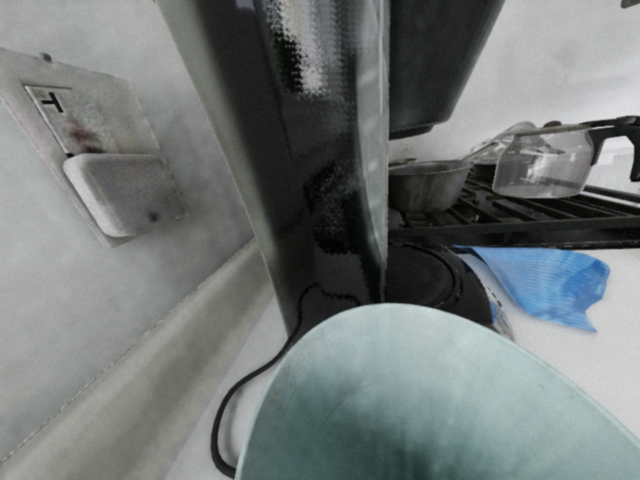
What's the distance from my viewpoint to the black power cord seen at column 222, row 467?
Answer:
5.7 inches
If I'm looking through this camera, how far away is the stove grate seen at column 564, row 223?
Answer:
12.6 inches
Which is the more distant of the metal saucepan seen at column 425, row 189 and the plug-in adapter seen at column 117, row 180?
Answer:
the metal saucepan
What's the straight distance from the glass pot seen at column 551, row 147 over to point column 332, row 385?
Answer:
23.0 inches
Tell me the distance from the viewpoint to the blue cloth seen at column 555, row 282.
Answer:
9.8 inches
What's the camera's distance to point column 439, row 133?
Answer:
37.4 inches
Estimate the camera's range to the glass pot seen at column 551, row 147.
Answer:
14.9 inches
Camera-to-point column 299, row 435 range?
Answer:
2.9 inches
